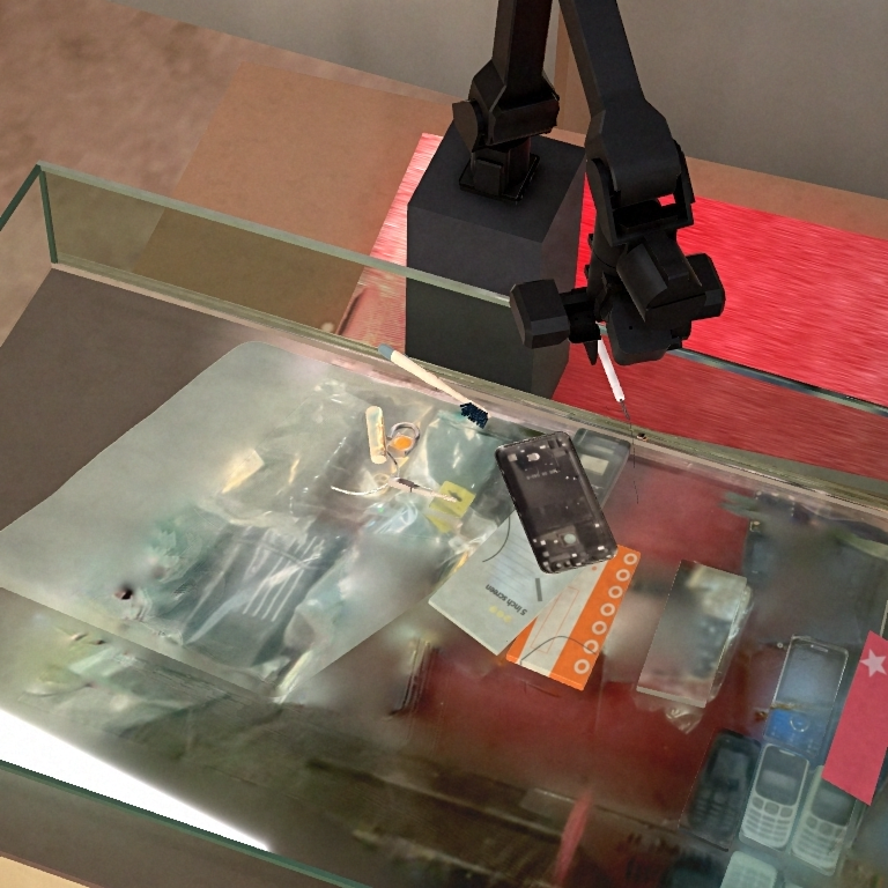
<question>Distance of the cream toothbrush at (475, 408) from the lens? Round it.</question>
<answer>It's 2.3 m away.</answer>
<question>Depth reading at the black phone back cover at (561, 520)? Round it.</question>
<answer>Roughly 2.3 m.</answer>
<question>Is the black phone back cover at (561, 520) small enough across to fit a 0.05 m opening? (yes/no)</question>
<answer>no</answer>
